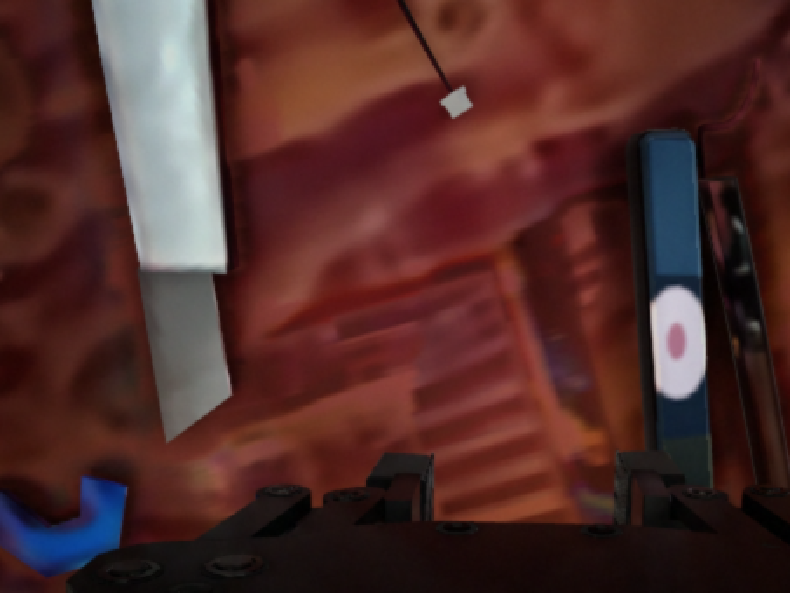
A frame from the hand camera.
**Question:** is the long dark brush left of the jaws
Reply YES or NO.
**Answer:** NO

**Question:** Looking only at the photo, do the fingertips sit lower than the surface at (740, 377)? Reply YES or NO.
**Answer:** YES

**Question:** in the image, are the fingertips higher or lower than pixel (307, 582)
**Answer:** higher

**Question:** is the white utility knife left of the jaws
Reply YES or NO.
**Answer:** YES

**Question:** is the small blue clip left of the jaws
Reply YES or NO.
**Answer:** YES

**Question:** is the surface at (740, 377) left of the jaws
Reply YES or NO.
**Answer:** NO

